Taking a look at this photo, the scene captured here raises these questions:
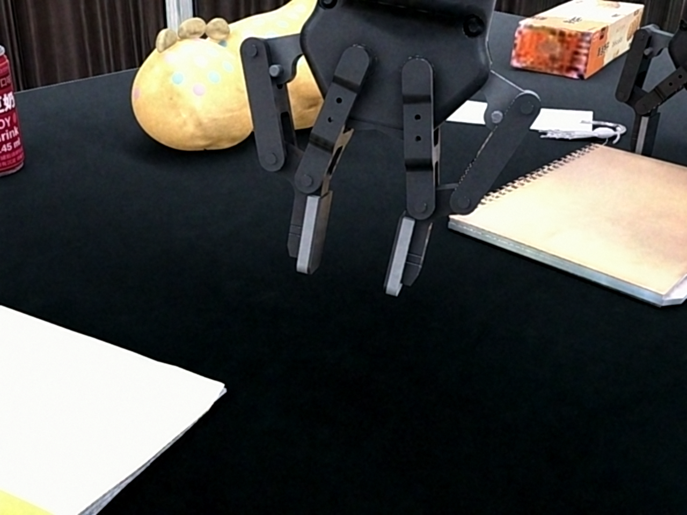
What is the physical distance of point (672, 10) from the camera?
4.592 ft

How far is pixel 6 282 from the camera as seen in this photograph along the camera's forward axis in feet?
1.479

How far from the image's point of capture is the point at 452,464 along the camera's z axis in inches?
12.92

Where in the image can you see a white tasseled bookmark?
[559, 119]

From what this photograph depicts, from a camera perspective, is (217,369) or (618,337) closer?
(217,369)

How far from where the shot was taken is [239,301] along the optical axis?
440 millimetres

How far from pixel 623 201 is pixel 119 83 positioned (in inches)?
20.70

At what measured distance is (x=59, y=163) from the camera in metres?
0.619

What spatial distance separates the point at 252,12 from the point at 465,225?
988 mm

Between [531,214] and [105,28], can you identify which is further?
[105,28]

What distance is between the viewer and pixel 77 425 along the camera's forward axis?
0.336 metres

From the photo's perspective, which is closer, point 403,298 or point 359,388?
point 359,388

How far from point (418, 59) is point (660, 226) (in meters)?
0.271

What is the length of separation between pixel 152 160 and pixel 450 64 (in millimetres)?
355

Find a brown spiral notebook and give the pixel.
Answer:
[644, 228]

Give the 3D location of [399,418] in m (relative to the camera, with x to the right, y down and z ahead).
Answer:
(0.025, 0.072, 0.354)

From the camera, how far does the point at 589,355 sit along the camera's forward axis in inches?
15.85

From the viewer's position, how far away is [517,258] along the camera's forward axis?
1.628 ft

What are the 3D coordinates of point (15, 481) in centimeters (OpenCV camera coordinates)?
(-12.4, 8.5, 30.1)
